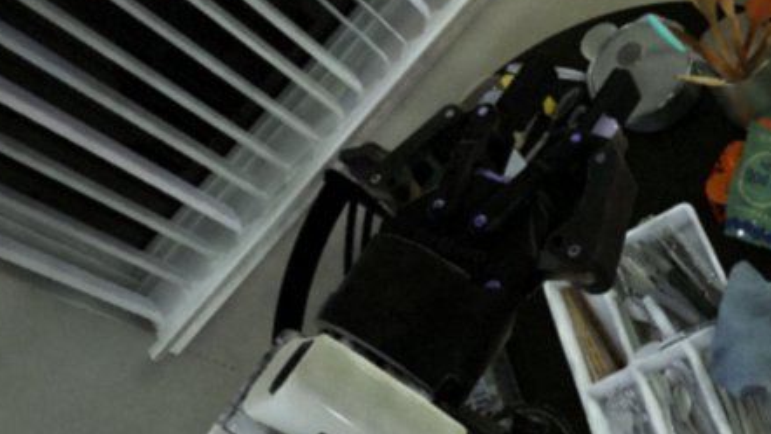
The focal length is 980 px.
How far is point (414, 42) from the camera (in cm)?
196.9
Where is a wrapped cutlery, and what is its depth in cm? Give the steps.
Position in the image: (696, 269)
Endpoints: (647, 216), (723, 294)
Apparent span = √((723 − 647)² + (294 − 216)²) = 109 px
True span ≈ 18.4 cm
Distance = focal length × true span / apparent span = 980 × 18.4 / 109 = 165.4 cm
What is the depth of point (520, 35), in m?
2.119
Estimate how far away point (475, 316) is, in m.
0.403
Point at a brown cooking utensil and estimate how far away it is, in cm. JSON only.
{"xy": [724, 0], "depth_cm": 156.8}
